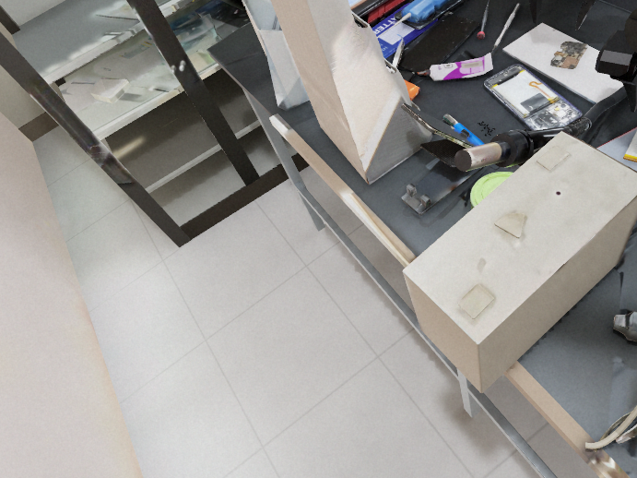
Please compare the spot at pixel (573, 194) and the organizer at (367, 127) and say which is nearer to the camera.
spot at pixel (573, 194)
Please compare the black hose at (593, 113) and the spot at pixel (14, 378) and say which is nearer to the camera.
black hose at (593, 113)
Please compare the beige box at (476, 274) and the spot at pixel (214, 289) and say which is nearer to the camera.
beige box at (476, 274)
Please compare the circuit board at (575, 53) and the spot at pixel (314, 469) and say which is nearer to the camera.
circuit board at (575, 53)
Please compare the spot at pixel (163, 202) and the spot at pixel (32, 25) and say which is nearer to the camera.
spot at pixel (32, 25)
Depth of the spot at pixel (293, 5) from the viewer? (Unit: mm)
624
